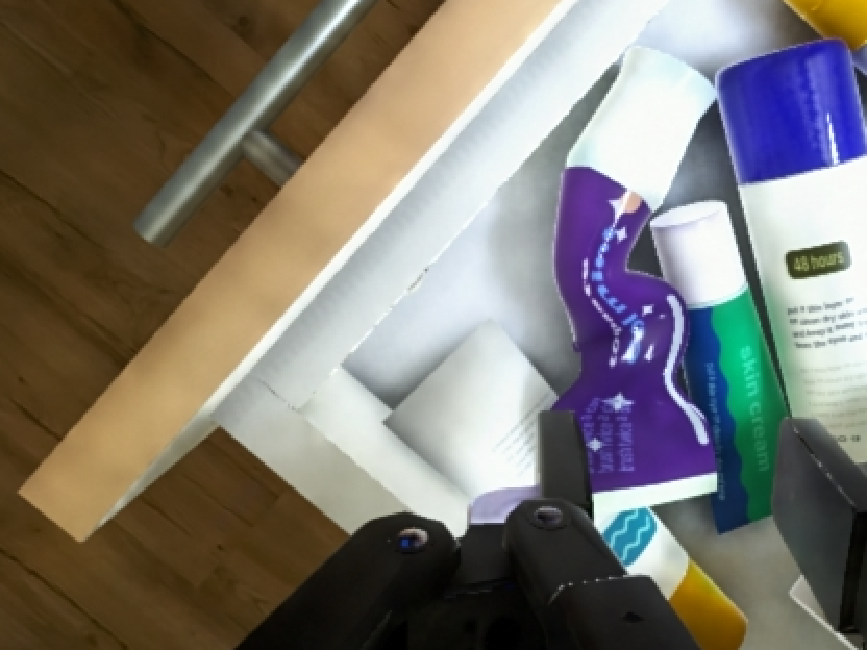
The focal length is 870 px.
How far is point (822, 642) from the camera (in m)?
0.29
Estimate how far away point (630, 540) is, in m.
0.26
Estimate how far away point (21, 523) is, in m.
1.02
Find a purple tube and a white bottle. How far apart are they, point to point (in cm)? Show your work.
Purple tube: pixel (613, 342), depth ≈ 24.5 cm
White bottle: pixel (855, 292), depth ≈ 23.8 cm
Gap across the image ≈ 6.7 cm
Depth gap = 24.5 - 23.8 = 0.7 cm
Total distance = sqrt(gap across the image^2 + depth gap^2) = sqrt(6.7^2 + 0.7^2) = 6.7 cm
